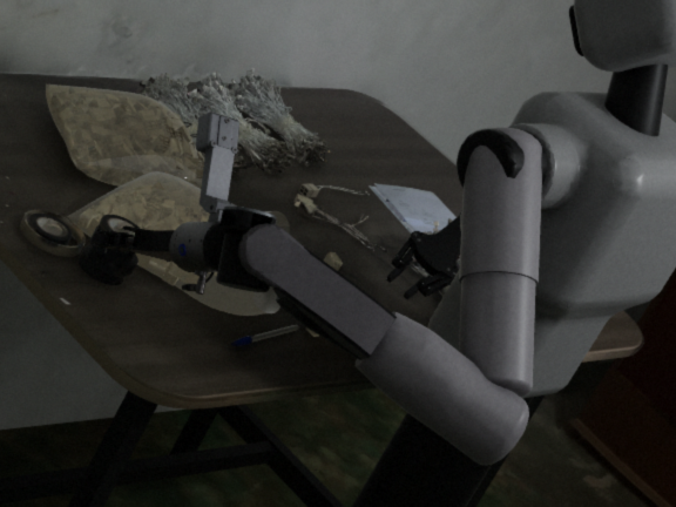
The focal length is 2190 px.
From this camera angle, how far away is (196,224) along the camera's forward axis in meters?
2.45

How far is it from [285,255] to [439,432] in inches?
10.56

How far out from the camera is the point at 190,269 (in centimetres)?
246.4

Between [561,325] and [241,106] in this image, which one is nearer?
[561,325]

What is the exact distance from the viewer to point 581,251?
2.58m

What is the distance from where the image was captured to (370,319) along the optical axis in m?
2.37

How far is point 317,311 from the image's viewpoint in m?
2.35

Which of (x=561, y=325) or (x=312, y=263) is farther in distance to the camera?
(x=561, y=325)

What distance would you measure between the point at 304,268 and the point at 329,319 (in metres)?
0.06

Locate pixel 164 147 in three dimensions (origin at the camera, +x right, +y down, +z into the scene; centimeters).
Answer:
(-24.3, -14.9, 308.1)

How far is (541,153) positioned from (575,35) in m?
0.20

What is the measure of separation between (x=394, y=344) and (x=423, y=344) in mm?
31

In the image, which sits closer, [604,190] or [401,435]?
[604,190]

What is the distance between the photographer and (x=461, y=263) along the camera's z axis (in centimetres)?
248.3

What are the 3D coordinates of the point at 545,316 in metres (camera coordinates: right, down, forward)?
(0.251, 0.076, 2.661)

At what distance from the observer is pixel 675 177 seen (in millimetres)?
2611

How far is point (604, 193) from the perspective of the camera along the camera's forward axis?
255.2cm
